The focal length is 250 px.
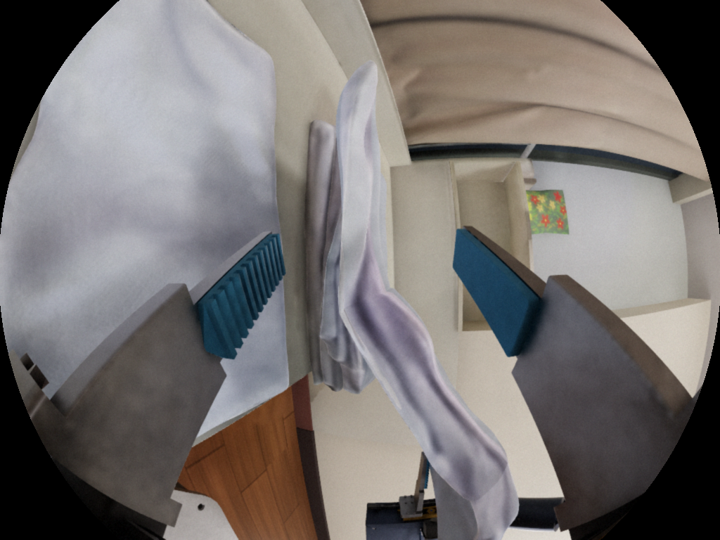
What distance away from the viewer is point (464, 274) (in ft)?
0.255

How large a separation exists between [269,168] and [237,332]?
0.207 metres

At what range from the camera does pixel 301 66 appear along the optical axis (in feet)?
0.913

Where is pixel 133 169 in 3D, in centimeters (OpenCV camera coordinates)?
(-12.8, -5.7, 9.1)

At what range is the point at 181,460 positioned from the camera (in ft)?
0.096

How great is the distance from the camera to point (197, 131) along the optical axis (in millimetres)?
134

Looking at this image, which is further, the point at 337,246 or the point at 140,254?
the point at 337,246

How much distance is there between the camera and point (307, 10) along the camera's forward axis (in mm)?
269

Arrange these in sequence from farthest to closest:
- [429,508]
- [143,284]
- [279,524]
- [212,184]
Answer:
[279,524], [429,508], [212,184], [143,284]

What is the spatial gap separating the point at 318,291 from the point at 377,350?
204mm

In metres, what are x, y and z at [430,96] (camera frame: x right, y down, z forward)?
(0.220, -0.539, 0.624)

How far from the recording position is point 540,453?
0.749 metres

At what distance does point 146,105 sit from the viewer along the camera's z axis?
0.284ft

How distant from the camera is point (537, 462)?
0.746 metres

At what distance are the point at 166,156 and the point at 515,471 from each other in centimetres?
154.9

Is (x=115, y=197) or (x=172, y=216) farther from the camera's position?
(x=172, y=216)

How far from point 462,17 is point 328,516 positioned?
2.313m
